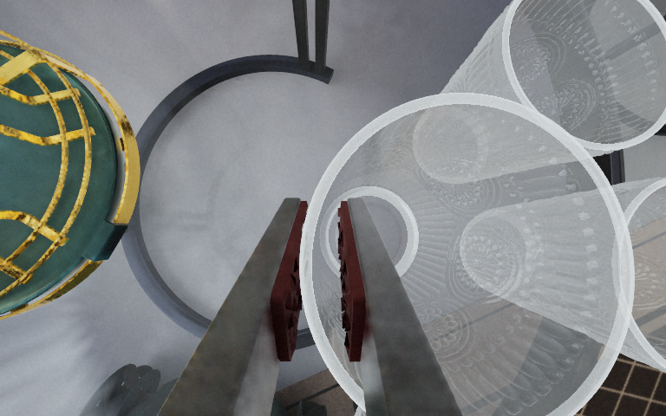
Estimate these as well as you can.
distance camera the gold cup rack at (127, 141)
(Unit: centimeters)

15.3 centimeters

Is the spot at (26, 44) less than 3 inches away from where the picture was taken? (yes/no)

no

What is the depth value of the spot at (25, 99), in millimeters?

127 millimeters

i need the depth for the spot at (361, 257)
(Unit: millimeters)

41 millimeters

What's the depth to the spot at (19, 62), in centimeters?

12.8 centimeters

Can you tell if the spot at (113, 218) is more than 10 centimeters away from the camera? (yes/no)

yes

